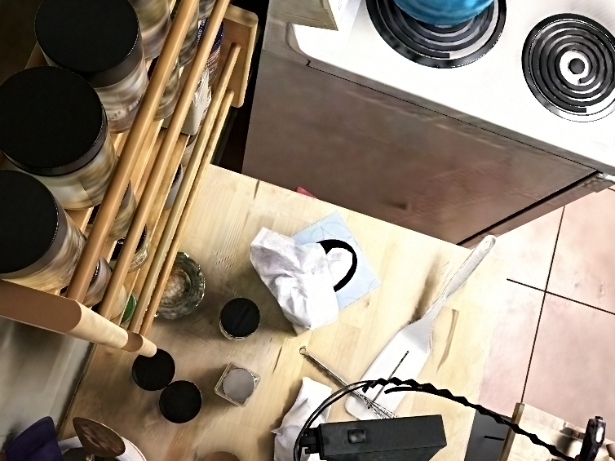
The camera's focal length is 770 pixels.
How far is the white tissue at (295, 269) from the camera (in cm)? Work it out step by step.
Real span ≈ 13.6 cm
Endpoints: (272, 231), (329, 323)
Span in the image = sqrt((329 - 272)^2 + (323 - 231)^2) = 108 px
Distance = focal length * real span / span in the image = 770 * 13.6 / 108 = 97.0 cm
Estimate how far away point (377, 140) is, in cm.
143.6
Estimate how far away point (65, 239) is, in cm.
36.7
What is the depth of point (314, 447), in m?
0.807
